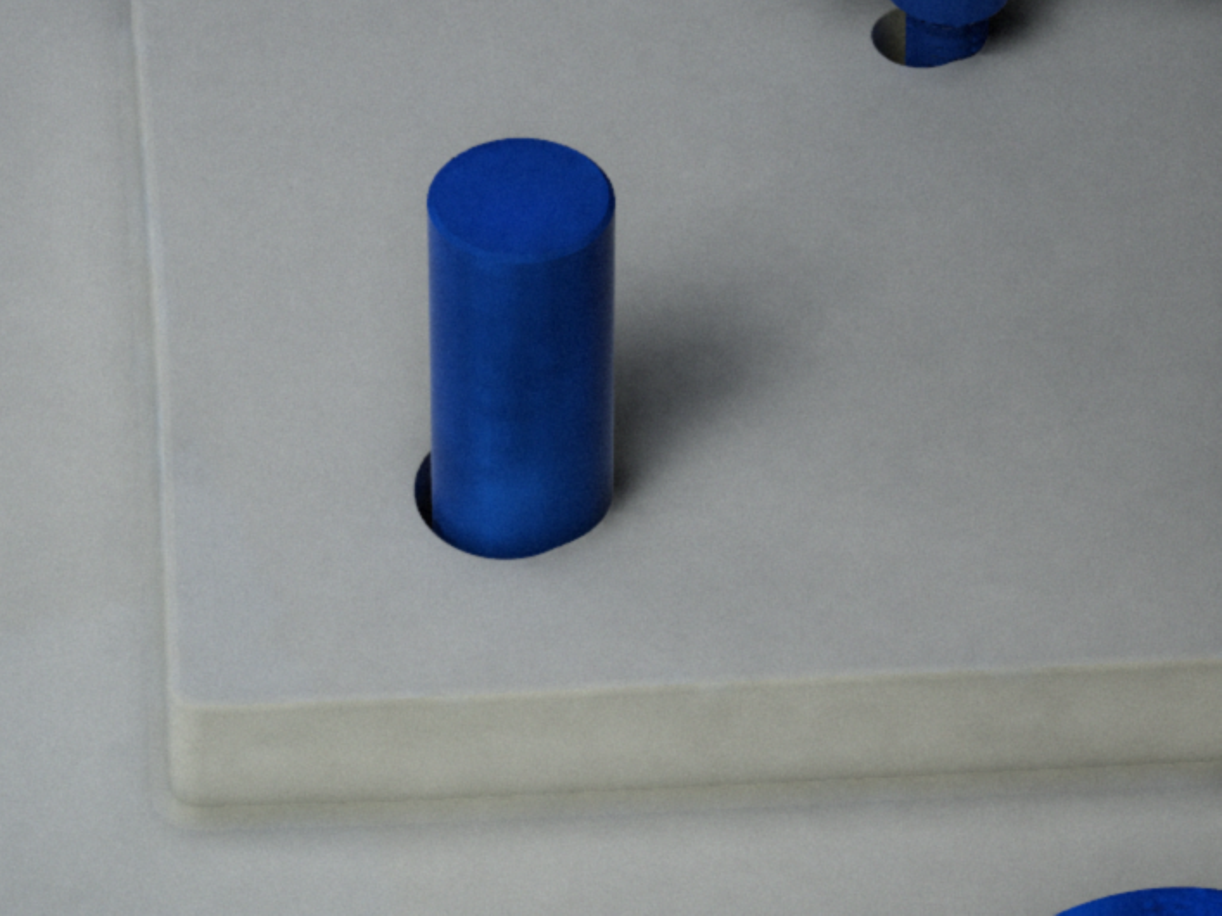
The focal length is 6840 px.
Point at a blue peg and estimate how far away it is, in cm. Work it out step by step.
Pixel: (502, 488)
Edge pixels: (429, 349), (613, 349)
Size in the image = 613 - 429 = 184 px
Real size ≈ 1.6 cm
Distance from the camera = focal length * real size / size in the image = 6840 * 1.6 / 184 = 59.5 cm
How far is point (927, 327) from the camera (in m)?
0.618
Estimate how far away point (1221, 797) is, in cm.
59.5
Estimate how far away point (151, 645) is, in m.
0.610
